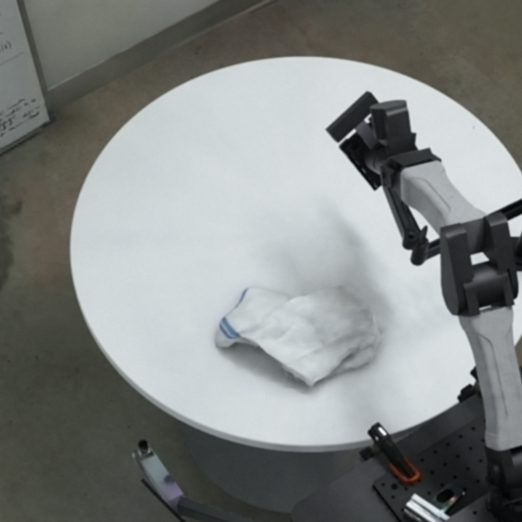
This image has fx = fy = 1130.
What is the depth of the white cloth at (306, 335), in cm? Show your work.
Physical size ≈ 29.7 cm
Opposite edges: (217, 338), (383, 334)
Size in pixels = sqrt((383 - 217)^2 + (338 - 334)^2) = 166 px
Distance = focal length * physical size / size in pixels = 1130 * 29.7 / 166 = 202.2 cm
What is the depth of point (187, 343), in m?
2.059
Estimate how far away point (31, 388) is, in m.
2.823
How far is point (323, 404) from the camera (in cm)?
200.0
